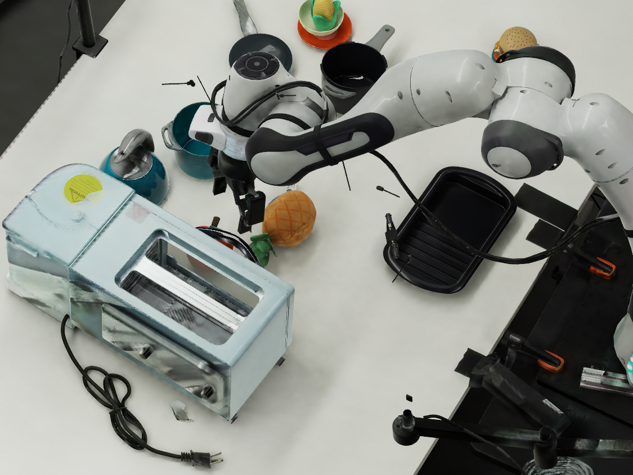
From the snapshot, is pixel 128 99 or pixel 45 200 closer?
pixel 45 200

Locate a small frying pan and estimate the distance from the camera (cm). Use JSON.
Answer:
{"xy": [246, 21], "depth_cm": 429.6}

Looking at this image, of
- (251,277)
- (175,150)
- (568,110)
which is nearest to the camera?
(568,110)

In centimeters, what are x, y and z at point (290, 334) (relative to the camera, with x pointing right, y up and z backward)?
(-4.2, -15.8, -390.2)

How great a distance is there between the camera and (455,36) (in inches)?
170.23

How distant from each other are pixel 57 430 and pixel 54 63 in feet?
4.981

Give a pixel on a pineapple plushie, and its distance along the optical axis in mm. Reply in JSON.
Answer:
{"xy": [292, 211], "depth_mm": 4019}

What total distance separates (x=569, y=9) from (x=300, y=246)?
716 millimetres

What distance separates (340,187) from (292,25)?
36.0cm

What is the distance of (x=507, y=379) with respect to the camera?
12.788 feet

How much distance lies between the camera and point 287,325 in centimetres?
386.1

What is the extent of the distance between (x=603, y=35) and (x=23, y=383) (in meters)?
1.244

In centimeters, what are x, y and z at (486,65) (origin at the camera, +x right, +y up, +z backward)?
(25.0, 25.3, -351.0)

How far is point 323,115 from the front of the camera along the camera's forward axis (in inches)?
145.95

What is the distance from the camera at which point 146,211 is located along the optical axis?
12.652ft

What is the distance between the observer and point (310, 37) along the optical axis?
4305 mm

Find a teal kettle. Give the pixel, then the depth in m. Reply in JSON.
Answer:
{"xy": [156, 179], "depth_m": 4.069}

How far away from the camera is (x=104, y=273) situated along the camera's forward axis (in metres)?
3.788

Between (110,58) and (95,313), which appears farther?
(110,58)

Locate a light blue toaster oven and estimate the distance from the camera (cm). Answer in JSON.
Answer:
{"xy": [149, 255], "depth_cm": 390.2}

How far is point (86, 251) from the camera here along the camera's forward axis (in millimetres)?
3810
